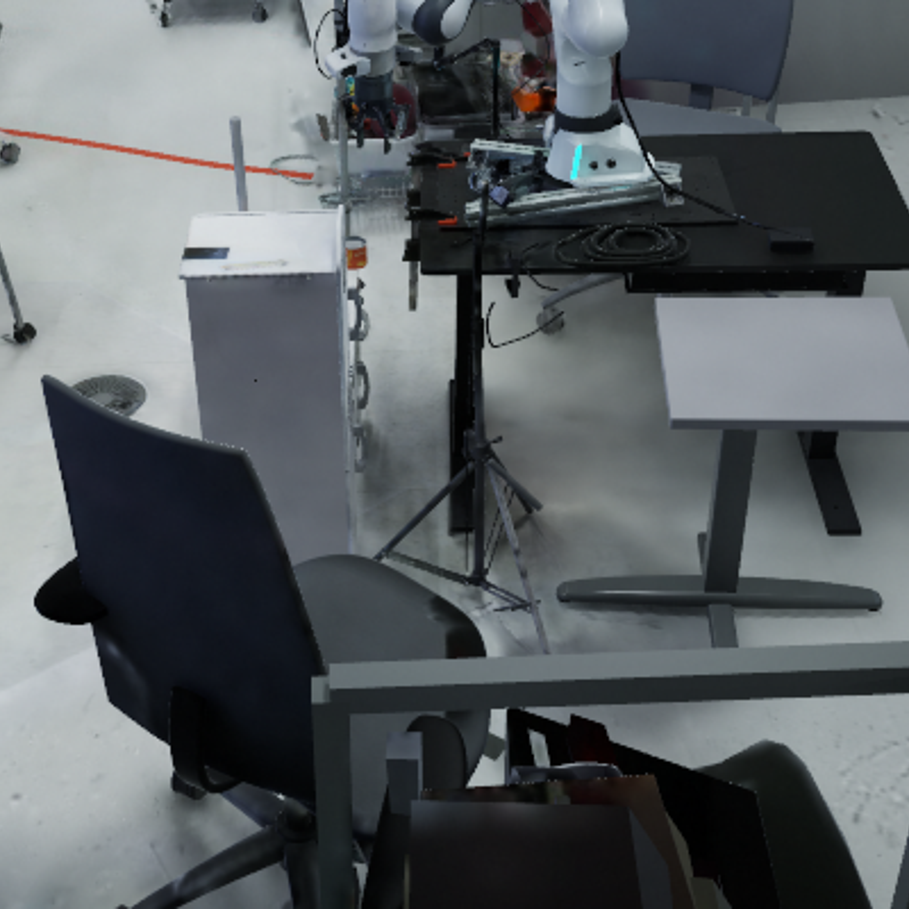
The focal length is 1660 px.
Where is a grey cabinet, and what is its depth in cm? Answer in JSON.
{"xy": [351, 526], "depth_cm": 348.8}
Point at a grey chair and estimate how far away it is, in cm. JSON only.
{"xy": [185, 601], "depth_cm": 239.9}
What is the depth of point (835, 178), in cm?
355.8
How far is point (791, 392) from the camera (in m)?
3.029
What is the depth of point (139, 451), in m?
2.276
